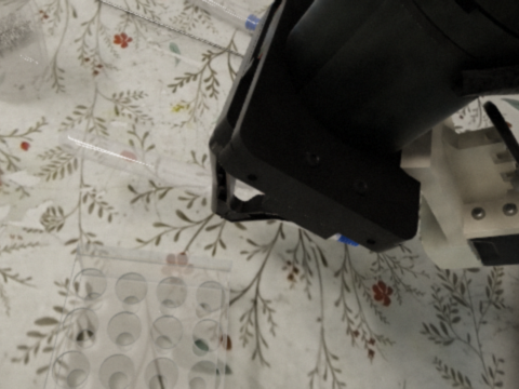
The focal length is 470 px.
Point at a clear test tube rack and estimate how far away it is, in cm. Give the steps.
Location: (108, 269)
Edge pixels: (61, 315), (227, 326)
Size in the image = sqrt((227 - 61)**2 + (326 - 315)**2) = 166 px
Physical size ~ 7.5 cm
Distance = focal length * physical size / size in the image = 470 * 7.5 / 166 = 21.2 cm
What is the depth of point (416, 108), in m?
0.131
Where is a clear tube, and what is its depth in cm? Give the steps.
Location: (102, 153)
Edge pixels: (132, 173), (140, 149)
Size in the image = sqrt((140 - 132)**2 + (173 - 149)**2) = 25 px
Physical size ~ 1.3 cm
Distance = focal length * physical size / size in the image = 470 * 1.3 / 25 = 24.4 cm
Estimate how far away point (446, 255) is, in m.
0.207
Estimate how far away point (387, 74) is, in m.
0.124
